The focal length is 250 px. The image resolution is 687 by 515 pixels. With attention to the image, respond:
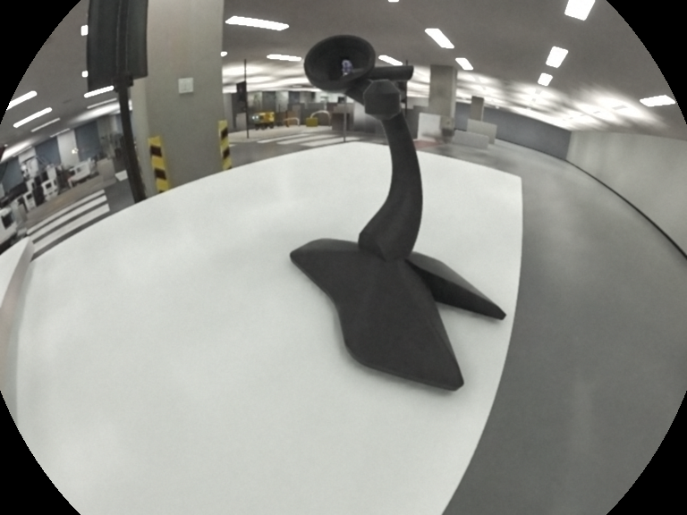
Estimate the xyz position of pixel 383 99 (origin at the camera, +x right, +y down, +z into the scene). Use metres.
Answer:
(0.023, -0.092, 0.127)

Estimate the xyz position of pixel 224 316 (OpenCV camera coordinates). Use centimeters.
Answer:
(-8.4, 4.2, 16.4)

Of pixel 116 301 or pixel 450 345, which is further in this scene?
pixel 116 301

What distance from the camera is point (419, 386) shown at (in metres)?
0.123

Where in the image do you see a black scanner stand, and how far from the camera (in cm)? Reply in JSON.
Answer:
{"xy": [405, 346], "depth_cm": 12.8}

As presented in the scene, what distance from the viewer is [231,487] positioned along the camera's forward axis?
2.84 inches

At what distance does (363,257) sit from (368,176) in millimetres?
321

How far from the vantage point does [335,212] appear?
0.313m

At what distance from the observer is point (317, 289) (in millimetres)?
192

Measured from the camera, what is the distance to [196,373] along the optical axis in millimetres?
123

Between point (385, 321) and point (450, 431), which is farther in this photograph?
point (385, 321)

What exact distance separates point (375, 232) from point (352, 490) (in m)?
0.154

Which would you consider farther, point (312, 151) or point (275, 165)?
point (312, 151)

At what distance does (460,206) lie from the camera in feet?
1.138

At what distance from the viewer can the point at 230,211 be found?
1.048 feet

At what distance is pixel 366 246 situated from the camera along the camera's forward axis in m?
0.180

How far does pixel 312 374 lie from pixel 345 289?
60 millimetres

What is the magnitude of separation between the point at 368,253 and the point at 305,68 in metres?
0.137
